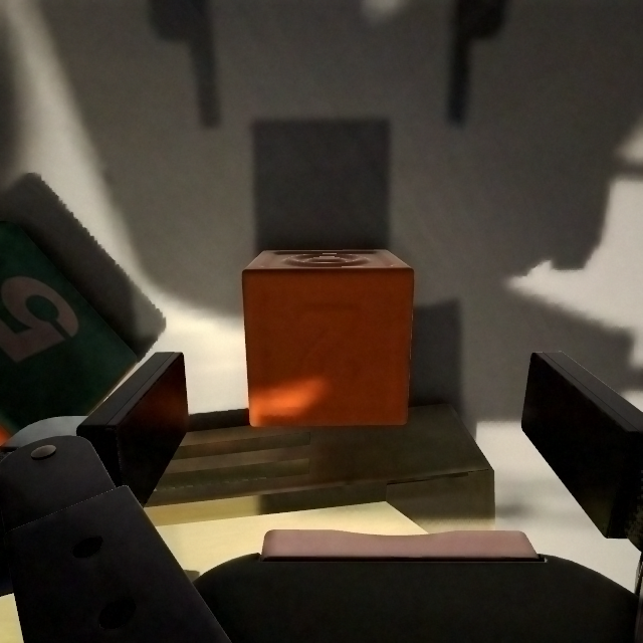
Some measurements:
Distance of the red-orange block at 358,308 from the lens in centimetres? Format: JSON
=> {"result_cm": 13.7}
More than 10 centimetres between the camera and the point at 181,161? Format: JSON
=> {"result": true}
Please tell me the depth of the point at 435,387 as seen from the camera. Measure in centimetres. Format: JSON
=> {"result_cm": 20.2}
From where this photo was taken, how far away is the point at 2,292 in centimetres? Format: JSON
=> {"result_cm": 14.3}
Tell me how far into the scene the point at 242,245 sits, measured from the camera. Measure in centimetres. Format: JSON
=> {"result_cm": 18.4}
